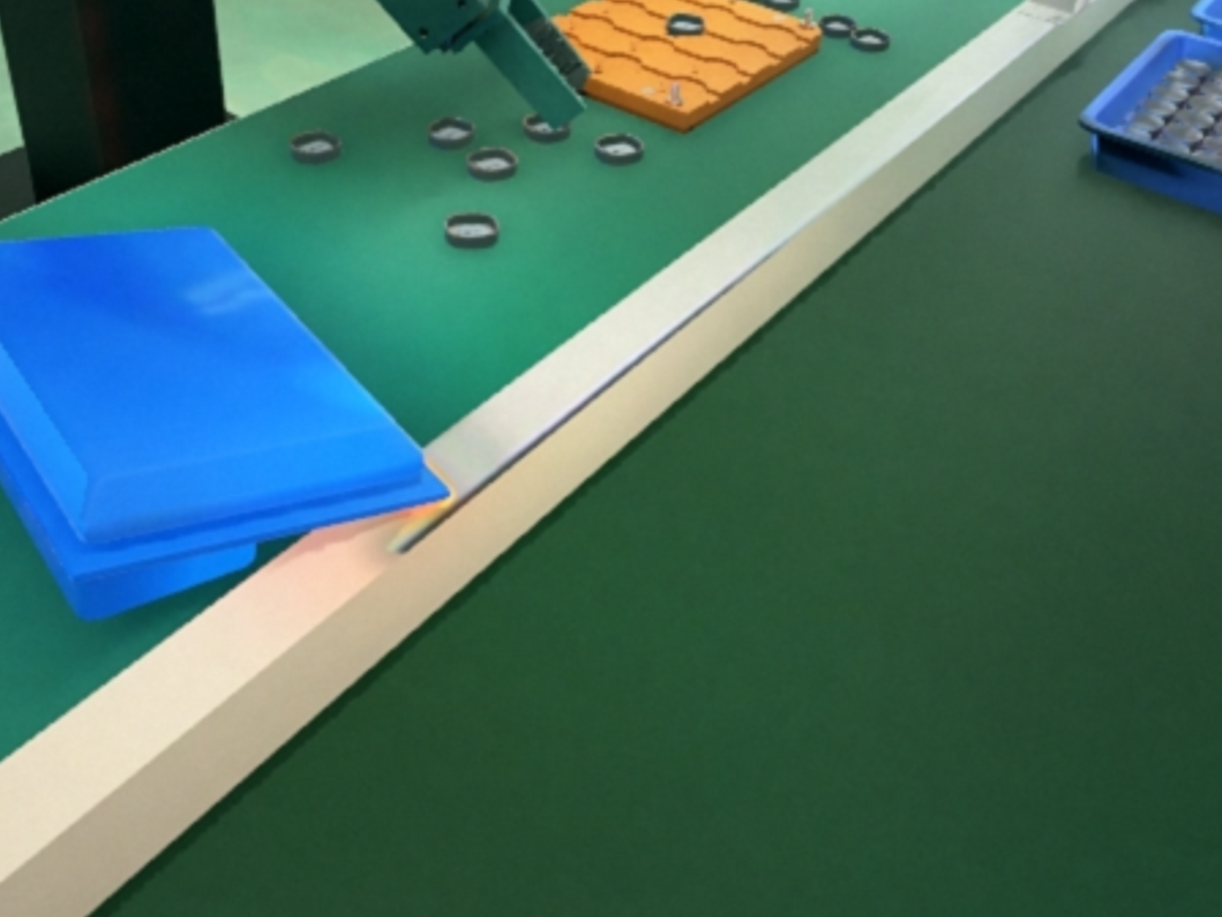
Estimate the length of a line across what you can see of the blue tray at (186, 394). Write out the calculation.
Physical size: about 14.2 cm
Edge pixels: (0, 481), (292, 314)
Apparent size = sqrt((292 - 0)^2 + (481 - 314)^2) = 336 px
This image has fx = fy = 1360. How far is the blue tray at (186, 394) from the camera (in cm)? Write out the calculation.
Distance from the camera = focal length * physical size / apparent size = 1360 * 14.2 / 336 = 57.5 cm
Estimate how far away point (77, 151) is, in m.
1.225
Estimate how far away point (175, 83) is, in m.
1.227
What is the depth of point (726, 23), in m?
0.961
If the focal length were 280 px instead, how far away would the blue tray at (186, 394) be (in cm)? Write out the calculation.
Distance from the camera = focal length * physical size / apparent size = 280 * 14.2 / 336 = 11.8 cm
